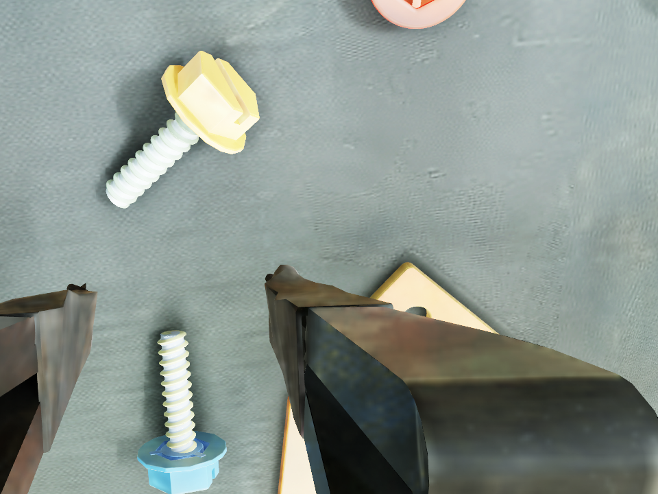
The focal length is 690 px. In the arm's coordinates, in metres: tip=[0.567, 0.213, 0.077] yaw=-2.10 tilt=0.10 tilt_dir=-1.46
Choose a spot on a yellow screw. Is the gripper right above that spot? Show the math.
Yellow screw: at (203, 88)
Going straight down, the gripper lands at: (181, 155)
Gap right in the picture ≈ 0.007 m
Gap up in the picture ≈ 0.028 m
Picture right, in the arm's axes = (cos(yaw), sin(yaw)) = (cos(-2.10), sin(-2.10)) = (-0.505, -0.863)
Picture up, in the arm's axes = (-sin(yaw), cos(yaw)) = (0.863, -0.505)
Move = gap right × picture right + gap up × picture up = 0.007 × (-0.505, -0.863) + 0.028 × (0.863, -0.505) = (0.021, -0.020) m
Target = tip + move = (0.567, 0.213) + (0.021, -0.020) = (0.588, 0.193) m
Length of the move = √(0.021² + (-0.020)²) = 0.029 m
Lined up (within 0.02 m)? 0.029 ≥ 0.02, so no
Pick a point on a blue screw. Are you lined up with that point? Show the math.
Blue screw: at (197, 455)
Going straight down, the gripper lands at: (181, 155)
Gap right in the picture ≈ 0.003 m
Gap up in the picture ≈ -0.107 m
Picture right, in the arm's axes = (cos(yaw), sin(yaw)) = (cos(-2.10), sin(-2.10)) = (-0.505, -0.863)
Picture up, in the arm's axes = (-sin(yaw), cos(yaw)) = (0.863, -0.505)
Move = gap right × picture right + gap up × picture up = 0.003 × (-0.505, -0.863) + (-0.107) × (0.863, -0.505) = (-0.094, 0.051) m
Target = tip + move = (0.567, 0.213) + (-0.094, 0.051) = (0.473, 0.264) m
Length of the move = √((-0.094)² + 0.051²) = 0.107 m
Lined up (within 0.02 m)? 0.107 ≥ 0.02, so no
